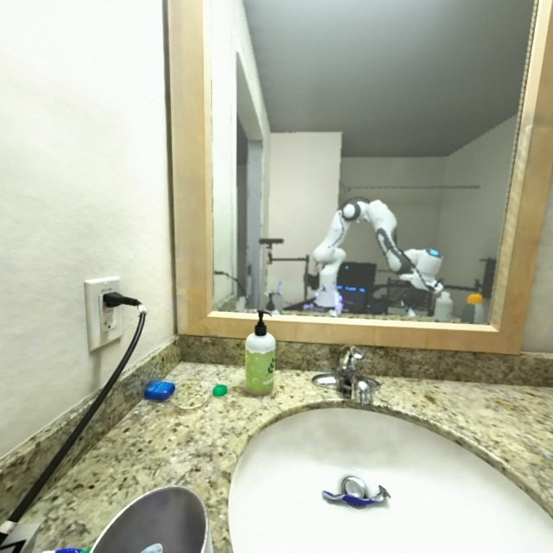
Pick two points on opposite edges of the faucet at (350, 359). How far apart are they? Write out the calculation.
Actual size ≈ 5.5 cm
Edges: (340, 349), (358, 367)
Size in pixels = sqrt((358 - 340)^2 + (367 - 349)^2) = 25 px
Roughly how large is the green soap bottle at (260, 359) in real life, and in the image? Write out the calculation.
Actual size ≈ 12.9 cm
Edges: (260, 336), (260, 395)
Size in pixels = 395 - 336 = 59 px
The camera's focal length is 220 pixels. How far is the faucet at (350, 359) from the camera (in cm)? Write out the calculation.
Distance from the camera = focal length * actual size / size in pixels = 220 * 5.5 / 25 = 48.4 cm
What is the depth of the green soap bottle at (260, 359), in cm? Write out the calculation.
Distance from the camera = focal length * actual size / size in pixels = 220 * 12.9 / 59 = 48.1 cm
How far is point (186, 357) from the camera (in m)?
0.610
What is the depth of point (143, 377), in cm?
46.0
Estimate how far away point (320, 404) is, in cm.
47.1
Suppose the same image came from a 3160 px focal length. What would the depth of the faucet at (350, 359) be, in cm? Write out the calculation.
Distance from the camera = focal length * actual size / size in pixels = 3160 * 5.5 / 25 = 695.2 cm
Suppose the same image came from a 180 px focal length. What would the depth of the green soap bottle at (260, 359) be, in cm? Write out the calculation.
Distance from the camera = focal length * actual size / size in pixels = 180 * 12.9 / 59 = 39.4 cm
